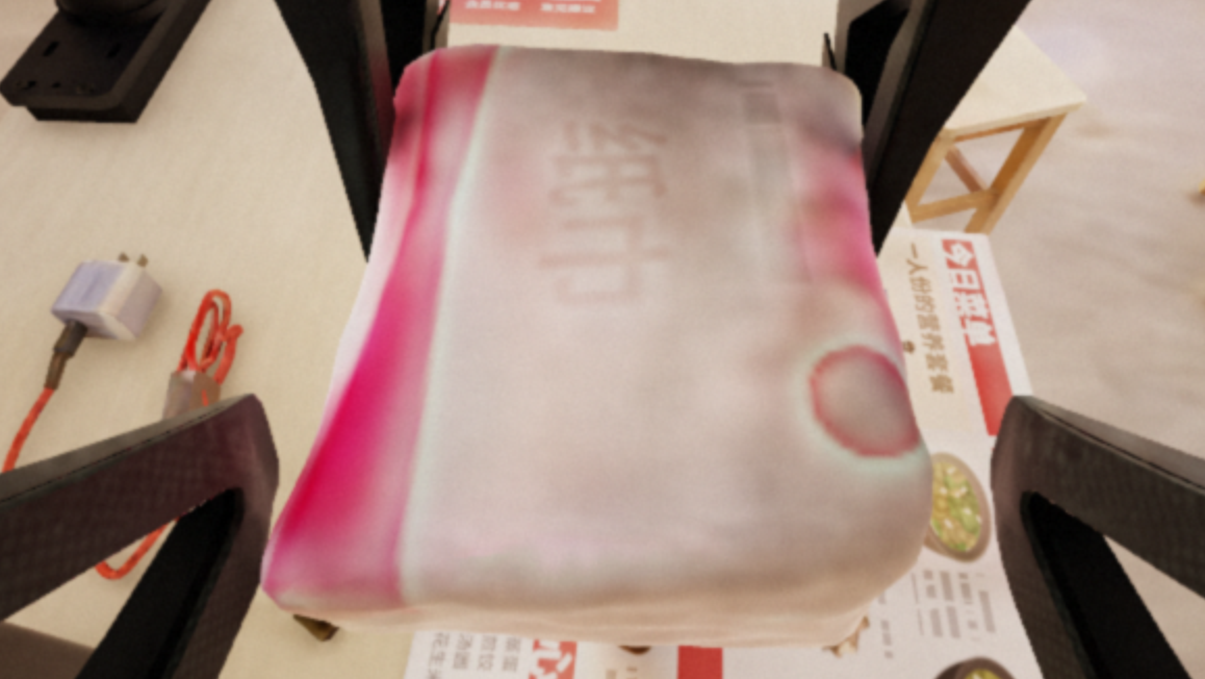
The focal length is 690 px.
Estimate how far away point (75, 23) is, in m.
0.460
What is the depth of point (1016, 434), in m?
0.086
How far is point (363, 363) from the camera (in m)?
0.095
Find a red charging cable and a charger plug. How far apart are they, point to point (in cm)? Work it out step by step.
Red charging cable: pixel (202, 392), depth ≈ 32.7 cm
Charger plug: pixel (105, 309), depth ≈ 34.0 cm
Gap across the image ≈ 6.8 cm
Depth gap = 34.0 - 32.7 = 1.3 cm
Total distance = sqrt(gap across the image^2 + depth gap^2) = sqrt(6.8^2 + 1.3^2) = 6.9 cm
